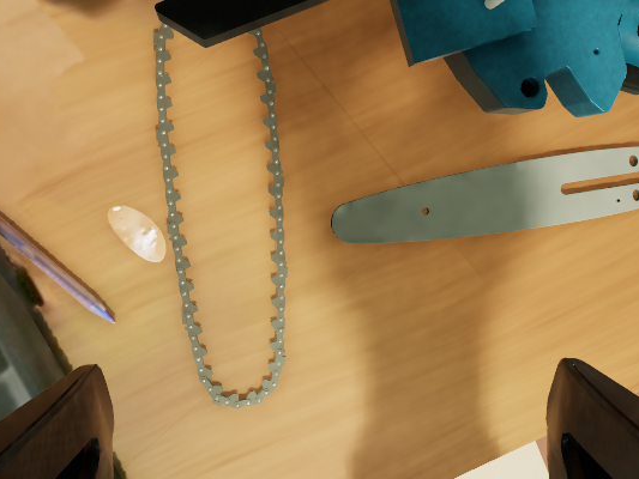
Operator: Please compute the straight-line distance between the chainsaw guide bar at (x=460, y=198) and the saw chain at (x=193, y=308).
Robot: Best guess: 0.161 m.
Operator: How far away from the viewer does the saw chain at (x=193, y=308) sit?
Robot: About 0.307 m from the camera.
Operator: How far is the point at (x=413, y=216) away from the point at (x=127, y=228)?
Robot: About 0.156 m apart.
Operator: If you stretched a string from the point at (x=213, y=6) straight to the point at (x=576, y=432), how long would it be?
Robot: approx 0.171 m
Operator: Guess how far the chainsaw guide bar at (x=460, y=198) is from the lens.
Robot: The camera is 0.312 m from the chainsaw guide bar at (x=460, y=198).
